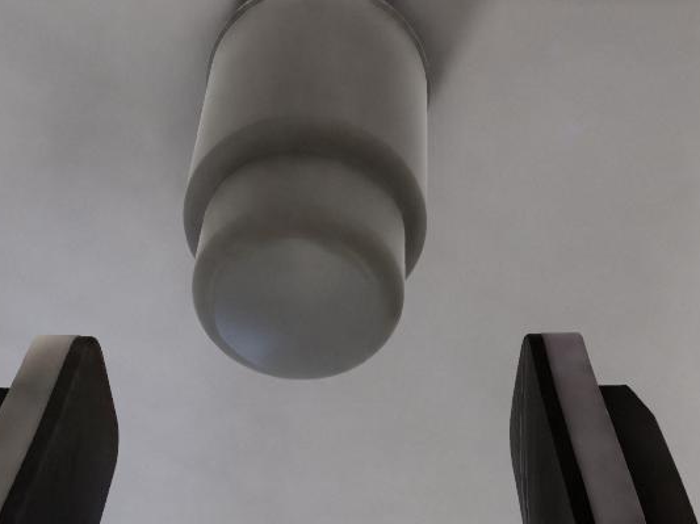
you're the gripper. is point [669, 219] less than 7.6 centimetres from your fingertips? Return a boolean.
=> False
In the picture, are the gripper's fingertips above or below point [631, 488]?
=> Above.
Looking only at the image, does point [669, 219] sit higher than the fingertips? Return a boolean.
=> True.
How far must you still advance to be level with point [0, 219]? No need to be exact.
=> About 8 centimetres.
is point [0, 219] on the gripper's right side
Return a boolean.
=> False
